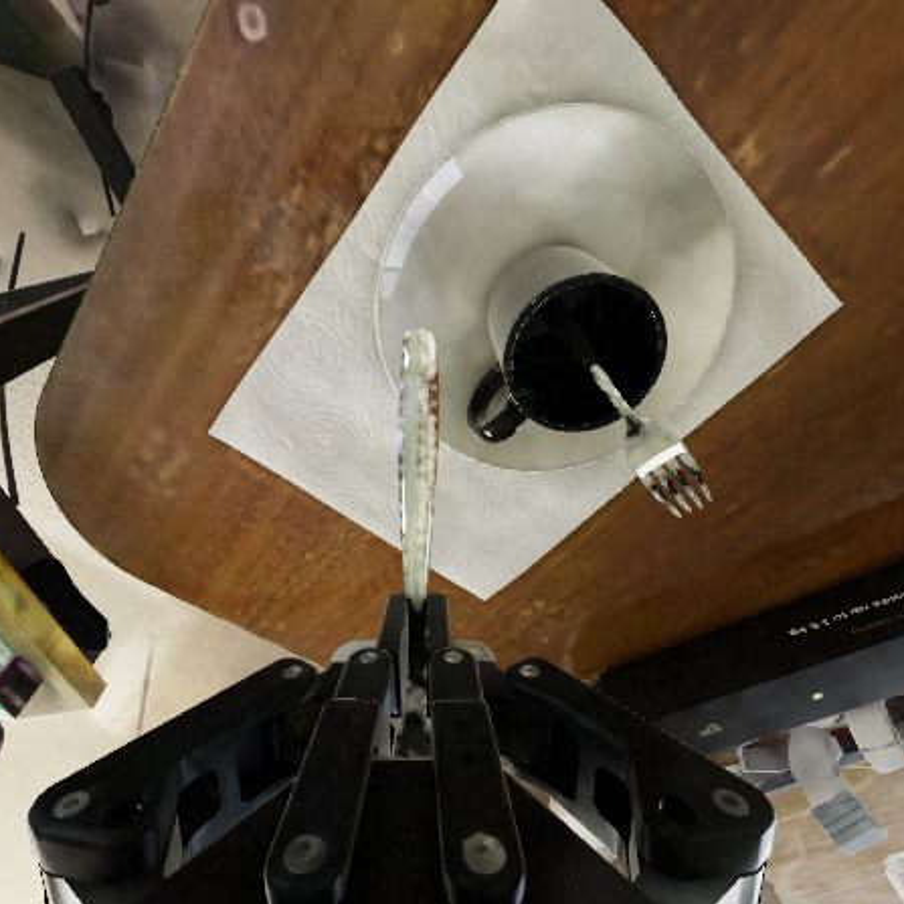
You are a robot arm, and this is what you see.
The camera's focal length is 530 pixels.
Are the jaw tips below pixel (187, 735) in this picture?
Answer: No.
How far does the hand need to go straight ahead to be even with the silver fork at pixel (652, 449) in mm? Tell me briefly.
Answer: 108 millimetres in the pointing direction.
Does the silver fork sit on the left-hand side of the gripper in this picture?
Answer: no
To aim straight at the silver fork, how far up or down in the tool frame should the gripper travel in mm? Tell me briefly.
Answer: Approximately 39 millimetres up.
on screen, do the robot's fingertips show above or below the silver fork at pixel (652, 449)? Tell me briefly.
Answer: The robot's fingertips appear below the silver fork at pixel (652, 449) in the photo.
